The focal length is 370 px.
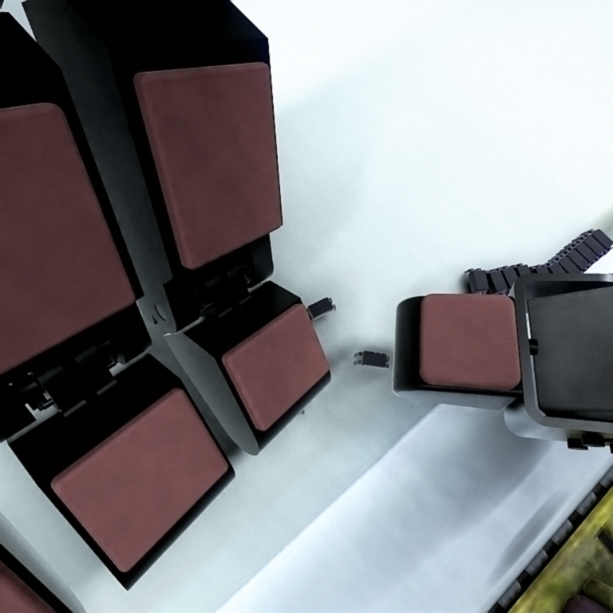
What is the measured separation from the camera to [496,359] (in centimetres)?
8.0

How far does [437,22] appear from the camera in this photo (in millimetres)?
169

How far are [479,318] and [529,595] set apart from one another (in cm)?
8.9

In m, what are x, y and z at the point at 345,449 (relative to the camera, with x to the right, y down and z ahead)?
(0.012, 0.044, 0.113)

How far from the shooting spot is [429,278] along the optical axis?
0.132 metres

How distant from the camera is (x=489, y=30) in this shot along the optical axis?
170 millimetres

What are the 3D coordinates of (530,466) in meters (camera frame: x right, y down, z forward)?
(0.071, 0.051, 0.117)

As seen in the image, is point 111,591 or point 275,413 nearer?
point 275,413

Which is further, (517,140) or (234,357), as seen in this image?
(517,140)

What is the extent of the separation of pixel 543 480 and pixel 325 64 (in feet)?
0.579

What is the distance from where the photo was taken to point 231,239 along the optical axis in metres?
0.068

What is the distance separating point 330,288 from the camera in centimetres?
12.8

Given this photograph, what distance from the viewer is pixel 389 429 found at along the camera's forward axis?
116 millimetres

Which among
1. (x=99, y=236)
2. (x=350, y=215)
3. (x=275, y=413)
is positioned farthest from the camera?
(x=350, y=215)

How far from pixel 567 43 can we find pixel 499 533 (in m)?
0.210

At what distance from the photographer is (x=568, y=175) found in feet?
0.489

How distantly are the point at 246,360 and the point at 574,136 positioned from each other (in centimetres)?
17.1
